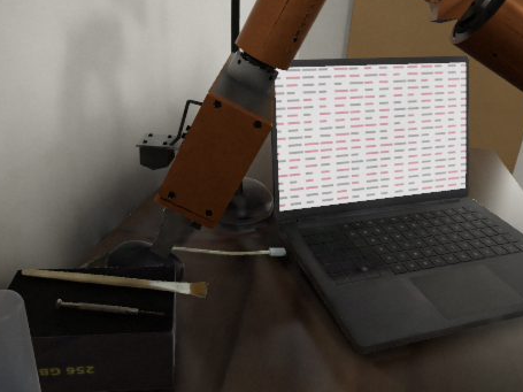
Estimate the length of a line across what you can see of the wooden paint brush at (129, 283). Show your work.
Real size: about 14.1 cm
Opposite edges: (55, 278), (206, 290)
Size in the image = sqrt((206 - 55)^2 + (290 - 278)^2) = 151 px
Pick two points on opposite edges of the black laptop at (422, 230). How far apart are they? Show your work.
Real size: about 35.3 cm
Opposite edges: (324, 58), (477, 326)
Size in the image = sqrt((477 - 324)^2 + (326 - 58)^2) = 309 px
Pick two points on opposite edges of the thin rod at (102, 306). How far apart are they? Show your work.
Real size: about 9.1 cm
Opposite edges: (56, 303), (163, 312)
Size in the image = sqrt((163 - 56)^2 + (312 - 303)^2) = 107 px
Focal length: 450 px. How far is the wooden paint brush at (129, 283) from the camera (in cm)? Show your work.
Distance = focal length * real size / size in the image = 450 * 14.1 / 151 = 42.0 cm
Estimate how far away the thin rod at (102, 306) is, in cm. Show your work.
Distance = focal length * real size / size in the image = 450 * 9.1 / 107 = 38.3 cm
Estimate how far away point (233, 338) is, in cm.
43.9
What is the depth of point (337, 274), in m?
0.506
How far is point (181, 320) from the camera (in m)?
0.459
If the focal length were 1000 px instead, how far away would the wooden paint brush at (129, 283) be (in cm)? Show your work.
Distance = focal length * real size / size in the image = 1000 * 14.1 / 151 = 93.4 cm
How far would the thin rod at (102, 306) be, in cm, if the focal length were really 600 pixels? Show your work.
Distance = focal length * real size / size in the image = 600 * 9.1 / 107 = 51.0 cm
